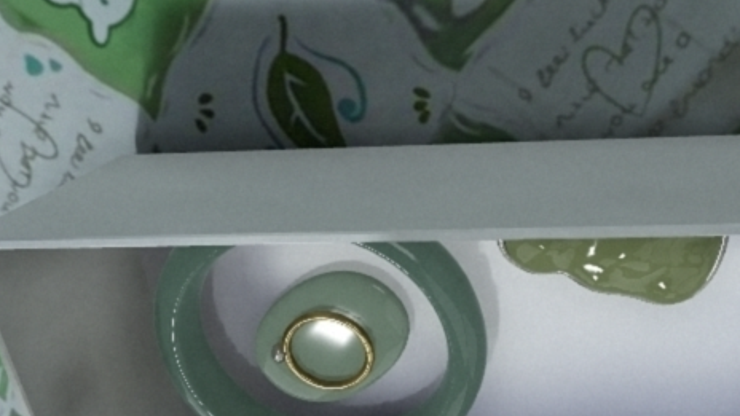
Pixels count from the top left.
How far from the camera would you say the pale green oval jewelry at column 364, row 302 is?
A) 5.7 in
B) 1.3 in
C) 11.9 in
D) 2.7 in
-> A) 5.7 in
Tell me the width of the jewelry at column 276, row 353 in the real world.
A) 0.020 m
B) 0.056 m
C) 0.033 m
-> A) 0.020 m
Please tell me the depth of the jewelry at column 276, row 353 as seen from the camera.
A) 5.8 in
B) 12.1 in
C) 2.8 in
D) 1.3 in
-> A) 5.8 in
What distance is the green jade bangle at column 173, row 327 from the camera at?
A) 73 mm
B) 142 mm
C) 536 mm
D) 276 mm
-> B) 142 mm
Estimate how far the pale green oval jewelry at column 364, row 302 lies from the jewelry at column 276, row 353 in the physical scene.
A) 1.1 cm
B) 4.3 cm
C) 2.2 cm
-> C) 2.2 cm
